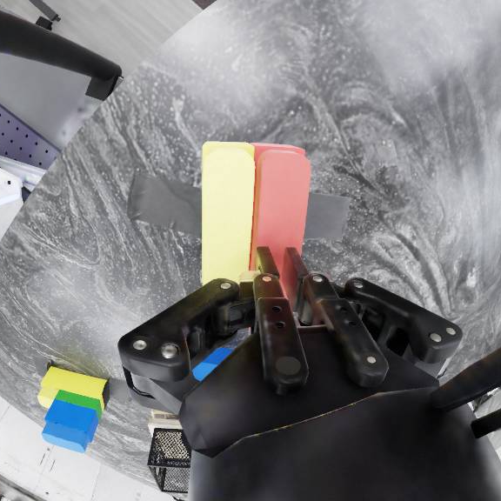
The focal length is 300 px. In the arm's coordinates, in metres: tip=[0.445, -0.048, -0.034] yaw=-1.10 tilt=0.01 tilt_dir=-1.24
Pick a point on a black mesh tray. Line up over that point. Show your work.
Black mesh tray: pixel (153, 441)
Going straight down, the gripper lands at: (273, 258)
Offset right in the image ≈ -0.114 m
Offset up in the image ≈ -0.276 m
Image right, in the arm's axes = (cos(yaw), sin(yaw)) = (cos(-1.10), sin(-1.10)) = (0.454, -0.891)
Image up, in the arm's axes = (-sin(yaw), cos(yaw)) = (0.891, 0.454)
Move = offset right * image right + offset up * image up = -0.114 * (0.454, -0.891) + (-0.276) * (0.891, 0.454) = (-0.298, -0.024) m
Goal = tip + move = (0.445, -0.048) + (-0.298, -0.024) = (0.147, -0.072) m
Length of the move = sqrt((-0.298)^2 + (-0.024)^2) = 0.299 m
Lined up already (within 0.02 m)? 0.299 >= 0.02, so no
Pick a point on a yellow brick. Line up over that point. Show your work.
Yellow brick: pixel (86, 388)
Going straight down, the gripper lands at: (273, 258)
Offset right in the image ≈ -0.220 m
Offset up in the image ≈ -0.251 m
Image right, in the arm's axes = (cos(yaw), sin(yaw)) = (cos(-1.10), sin(-1.10)) = (0.454, -0.891)
Image up, in the arm's axes = (-sin(yaw), cos(yaw)) = (0.891, 0.454)
Move = offset right * image right + offset up * image up = -0.220 * (0.454, -0.891) + (-0.251) * (0.891, 0.454) = (-0.324, 0.082) m
Goal = tip + move = (0.445, -0.048) + (-0.324, 0.082) = (0.121, 0.034) m
Length of the move = sqrt((-0.324)^2 + 0.082^2) = 0.334 m
Lined up already (within 0.02 m)? 0.334 >= 0.02, so no
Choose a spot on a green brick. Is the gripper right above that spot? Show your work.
Green brick: pixel (87, 400)
Going straight down, the gripper lands at: (273, 258)
Offset right in the image ≈ -0.211 m
Offset up in the image ≈ -0.252 m
Image right, in the arm's axes = (cos(yaw), sin(yaw)) = (cos(-1.10), sin(-1.10)) = (0.454, -0.891)
Image up, in the arm's axes = (-sin(yaw), cos(yaw)) = (0.891, 0.454)
Move = offset right * image right + offset up * image up = -0.211 * (0.454, -0.891) + (-0.252) * (0.891, 0.454) = (-0.320, 0.074) m
Goal = tip + move = (0.445, -0.048) + (-0.320, 0.074) = (0.125, 0.026) m
Length of the move = sqrt((-0.320)^2 + 0.074^2) = 0.328 m
Lined up (within 0.02 m)? 0.328 >= 0.02, so no
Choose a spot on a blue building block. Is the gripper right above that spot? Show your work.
Blue building block: pixel (73, 430)
Going straight down, the gripper lands at: (273, 258)
Offset right in the image ≈ -0.214 m
Offset up in the image ≈ -0.252 m
Image right, in the arm's axes = (cos(yaw), sin(yaw)) = (cos(-1.10), sin(-1.10)) = (0.454, -0.891)
Image up, in the arm's axes = (-sin(yaw), cos(yaw)) = (0.891, 0.454)
Move = offset right * image right + offset up * image up = -0.214 * (0.454, -0.891) + (-0.252) * (0.891, 0.454) = (-0.322, 0.076) m
Goal = tip + move = (0.445, -0.048) + (-0.322, 0.076) = (0.123, 0.028) m
Length of the move = sqrt((-0.322)^2 + 0.076^2) = 0.331 m
Lined up (within 0.02 m)? 0.331 >= 0.02, so no
